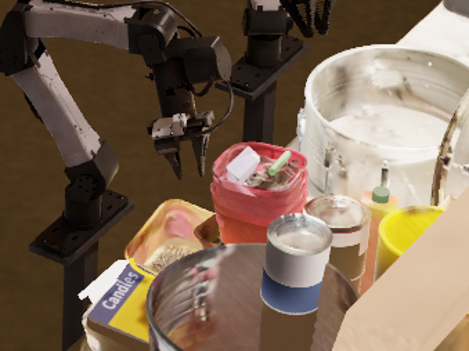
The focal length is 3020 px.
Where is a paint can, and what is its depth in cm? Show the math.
Location: (288, 288)
Endpoints: (262, 278), (322, 285)
Size in pixels = √((322 - 262)² + (285 - 278)²) = 60 px
Physical size ≈ 9.1 cm
Depth = focal length × physical size / size in pixels = 3020 × 9.1 / 60 = 458.0 cm
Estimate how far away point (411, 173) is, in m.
5.174
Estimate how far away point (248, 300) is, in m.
4.635
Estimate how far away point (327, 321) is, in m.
4.580
